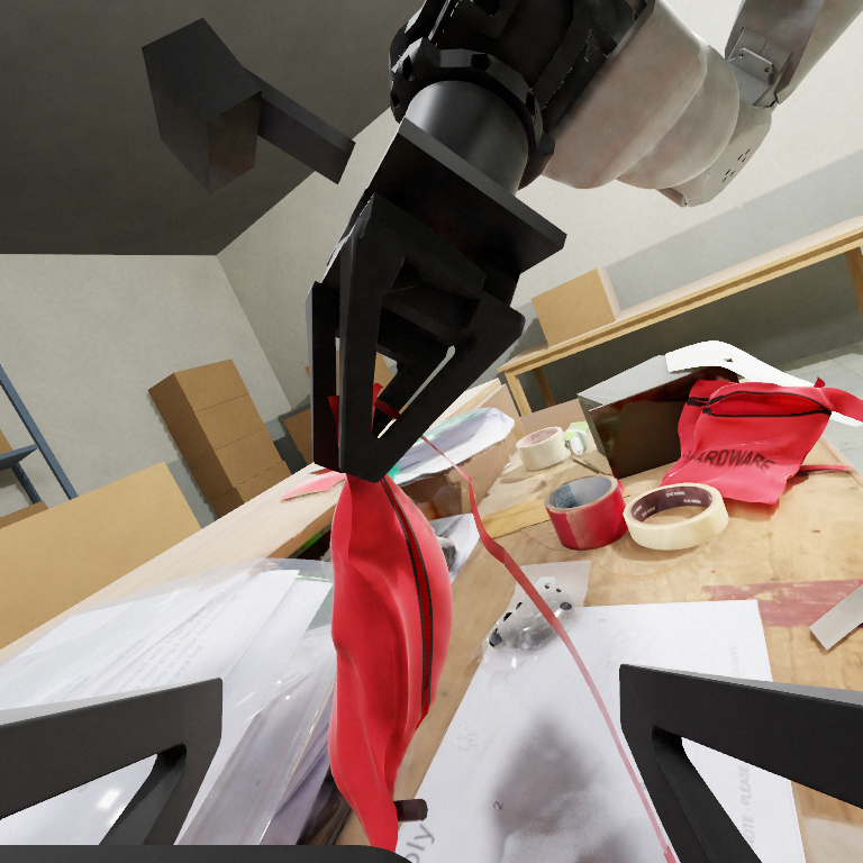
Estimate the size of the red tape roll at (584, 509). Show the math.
True size ≈ 8.4 cm
Edges: (554, 526), (624, 499)
Size in pixels = √((624 − 554)² + (526 − 499)²) = 75 px
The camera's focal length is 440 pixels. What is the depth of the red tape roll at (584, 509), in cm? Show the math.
Depth = focal length × true size ÷ size in pixels = 440 × 8.4 ÷ 75 = 49.3 cm
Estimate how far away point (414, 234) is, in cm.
14.2
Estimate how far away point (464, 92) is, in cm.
16.9
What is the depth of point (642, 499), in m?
0.505
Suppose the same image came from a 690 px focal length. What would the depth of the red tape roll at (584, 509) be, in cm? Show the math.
Depth = focal length × true size ÷ size in pixels = 690 × 8.4 ÷ 75 = 77.3 cm
